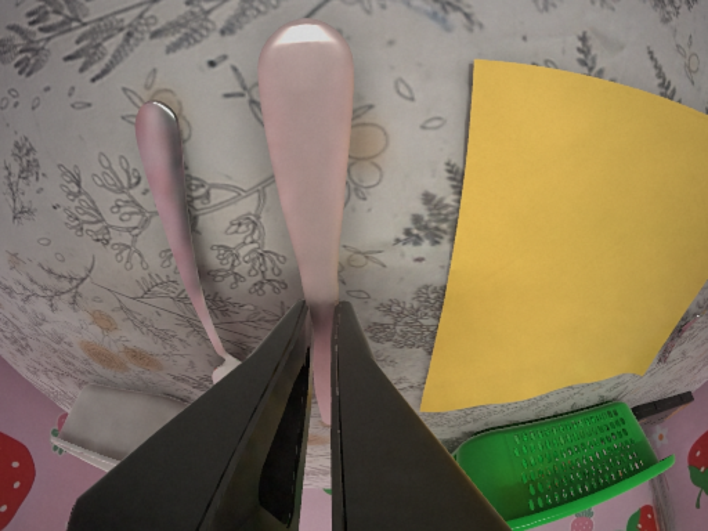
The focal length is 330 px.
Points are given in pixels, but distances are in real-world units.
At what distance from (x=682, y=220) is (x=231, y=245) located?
197 millimetres

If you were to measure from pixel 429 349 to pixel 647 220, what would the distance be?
120 millimetres

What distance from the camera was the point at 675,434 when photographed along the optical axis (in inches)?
16.43

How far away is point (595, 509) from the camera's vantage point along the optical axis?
0.431 m

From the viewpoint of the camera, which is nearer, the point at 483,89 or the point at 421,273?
the point at 483,89

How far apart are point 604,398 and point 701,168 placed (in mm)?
273

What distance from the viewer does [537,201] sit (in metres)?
0.092

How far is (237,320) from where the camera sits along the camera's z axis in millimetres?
138

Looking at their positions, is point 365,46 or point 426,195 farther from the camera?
point 426,195

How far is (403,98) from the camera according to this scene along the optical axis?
76 mm

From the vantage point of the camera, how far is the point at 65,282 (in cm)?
12.3

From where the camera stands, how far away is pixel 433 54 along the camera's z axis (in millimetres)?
68

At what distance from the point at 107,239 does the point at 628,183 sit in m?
0.201

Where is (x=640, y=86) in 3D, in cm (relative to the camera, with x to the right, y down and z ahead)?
(9.1, -5.7, 6.4)

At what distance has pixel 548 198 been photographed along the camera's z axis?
0.091 metres

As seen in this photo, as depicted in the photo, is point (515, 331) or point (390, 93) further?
point (515, 331)

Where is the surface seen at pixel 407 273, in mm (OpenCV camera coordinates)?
(20, 3, 119)
